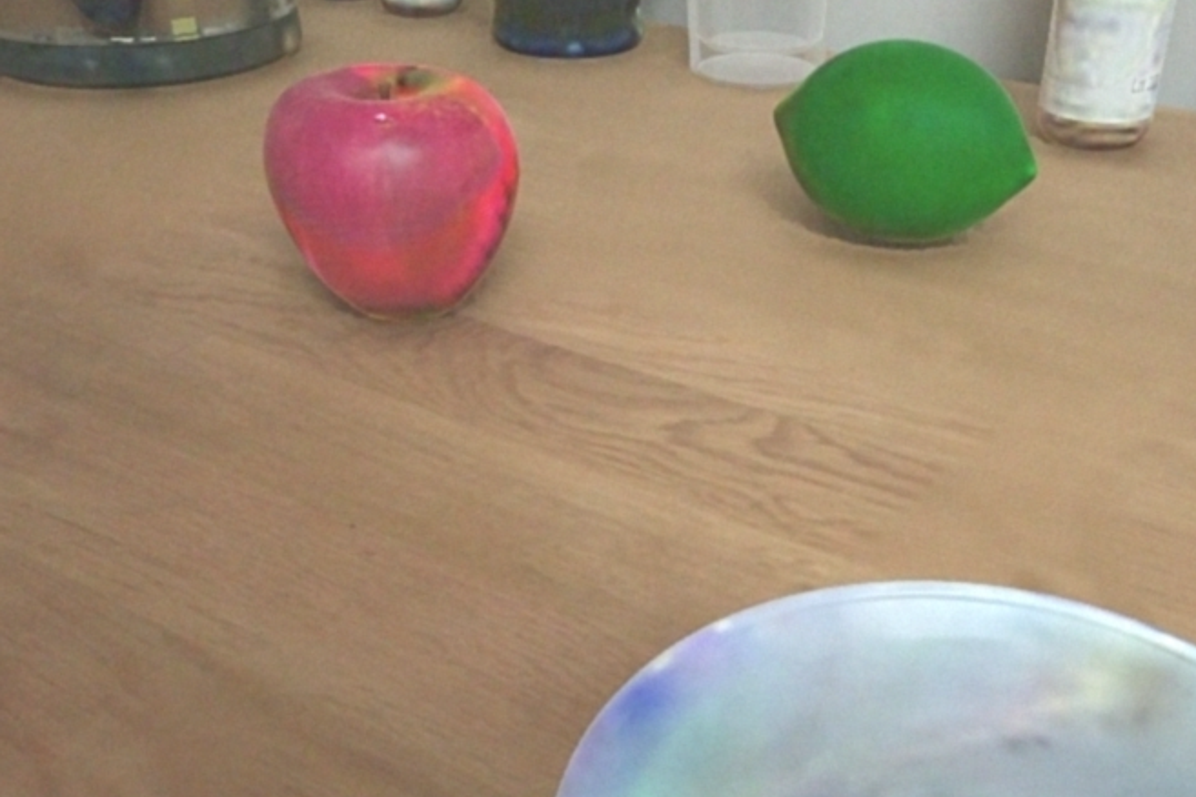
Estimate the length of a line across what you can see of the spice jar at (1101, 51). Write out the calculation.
True span ≈ 4.7 cm
Endpoints: (1048, 43), (1162, 61)
Span in the image = √((1162 - 1048)² + (61 - 43)²) = 115 px
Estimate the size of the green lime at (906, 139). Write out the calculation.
True span ≈ 7.3 cm
Endpoints: (804, 190), (1004, 91)
Span in the image = √((1004 - 804)² + (190 - 91)²) = 223 px
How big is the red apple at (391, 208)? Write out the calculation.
True span ≈ 7.7 cm
Endpoints: (391, 63), (391, 320)
Span in the image = 320 - 63 = 257 px
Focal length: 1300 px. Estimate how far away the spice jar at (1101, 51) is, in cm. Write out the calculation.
Distance = focal length · true span / span in the image = 1300 · 4.7 / 115 = 53.1 cm
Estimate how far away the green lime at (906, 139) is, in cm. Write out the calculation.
Distance = focal length · true span / span in the image = 1300 · 7.3 / 223 = 42.6 cm
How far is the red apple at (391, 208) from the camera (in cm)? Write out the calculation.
Distance = focal length · true span / span in the image = 1300 · 7.7 / 257 = 38.9 cm
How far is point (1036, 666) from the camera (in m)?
0.155
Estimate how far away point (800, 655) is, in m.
0.154
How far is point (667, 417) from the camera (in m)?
0.356
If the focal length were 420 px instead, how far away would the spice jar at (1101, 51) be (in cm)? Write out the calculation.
Distance = focal length · true span / span in the image = 420 · 4.7 / 115 = 17.2 cm
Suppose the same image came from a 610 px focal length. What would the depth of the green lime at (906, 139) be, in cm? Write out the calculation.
Distance = focal length · true span / span in the image = 610 · 7.3 / 223 = 20.0 cm
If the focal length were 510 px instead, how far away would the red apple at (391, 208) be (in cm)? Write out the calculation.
Distance = focal length · true span / span in the image = 510 · 7.7 / 257 = 15.3 cm
